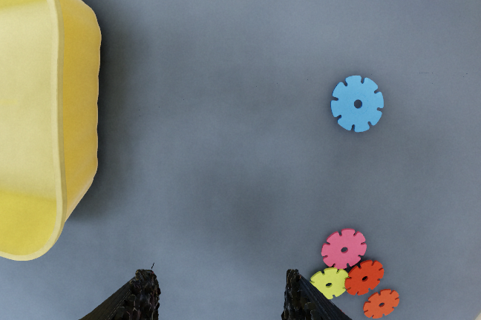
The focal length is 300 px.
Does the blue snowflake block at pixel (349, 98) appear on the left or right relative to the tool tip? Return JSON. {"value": "right"}
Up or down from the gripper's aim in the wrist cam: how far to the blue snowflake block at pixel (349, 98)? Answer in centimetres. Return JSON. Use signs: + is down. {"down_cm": -5.0}
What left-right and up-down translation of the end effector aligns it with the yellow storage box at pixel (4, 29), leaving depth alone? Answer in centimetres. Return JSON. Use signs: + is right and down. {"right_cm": -15.1, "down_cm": -10.8}
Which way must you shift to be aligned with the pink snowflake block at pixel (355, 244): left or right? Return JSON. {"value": "right"}
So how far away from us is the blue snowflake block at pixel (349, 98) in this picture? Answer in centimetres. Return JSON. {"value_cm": 15.2}
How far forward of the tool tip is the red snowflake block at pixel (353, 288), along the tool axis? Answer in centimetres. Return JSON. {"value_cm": 7.5}
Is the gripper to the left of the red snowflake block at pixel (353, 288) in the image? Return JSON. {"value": true}
